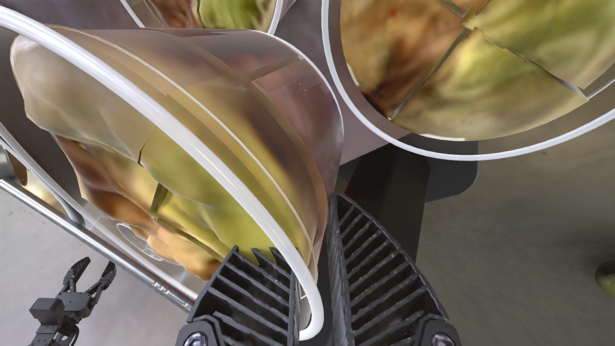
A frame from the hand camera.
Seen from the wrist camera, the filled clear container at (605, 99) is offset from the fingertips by 0.130 m to the right.
